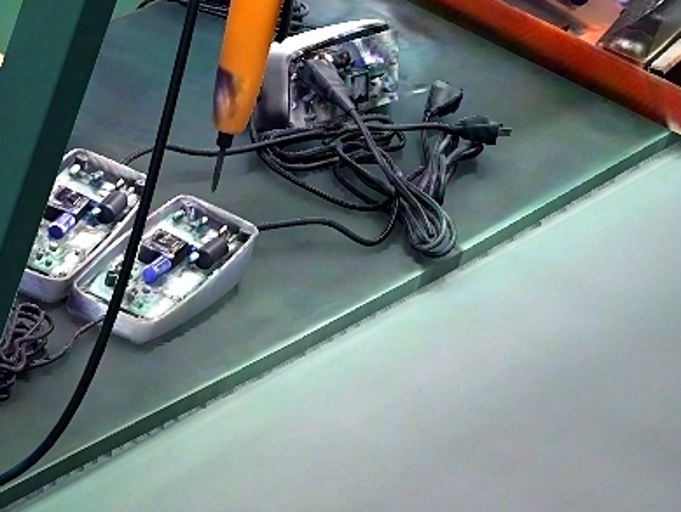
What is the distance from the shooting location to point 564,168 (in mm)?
4117

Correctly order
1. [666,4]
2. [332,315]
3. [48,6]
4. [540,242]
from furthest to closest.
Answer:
[666,4] → [540,242] → [332,315] → [48,6]

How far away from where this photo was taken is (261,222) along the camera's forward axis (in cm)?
380.9

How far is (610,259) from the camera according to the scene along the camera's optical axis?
13.168ft

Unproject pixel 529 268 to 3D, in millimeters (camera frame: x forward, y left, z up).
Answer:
(3943, -147, -9)

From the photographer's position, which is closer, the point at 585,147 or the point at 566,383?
the point at 566,383

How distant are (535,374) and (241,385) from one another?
282mm

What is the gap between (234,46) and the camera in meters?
3.522

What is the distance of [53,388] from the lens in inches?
135.04

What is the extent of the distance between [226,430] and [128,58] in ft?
1.982

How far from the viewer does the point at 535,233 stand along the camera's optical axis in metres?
4.013

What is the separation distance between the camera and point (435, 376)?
369.5cm

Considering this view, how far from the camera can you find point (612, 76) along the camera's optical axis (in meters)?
4.288

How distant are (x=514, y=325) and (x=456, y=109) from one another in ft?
1.084

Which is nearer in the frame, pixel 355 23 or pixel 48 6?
pixel 48 6

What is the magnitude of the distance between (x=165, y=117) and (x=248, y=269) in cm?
85.3

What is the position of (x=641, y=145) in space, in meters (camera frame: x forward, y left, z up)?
(4.223, -0.250, 0.091)
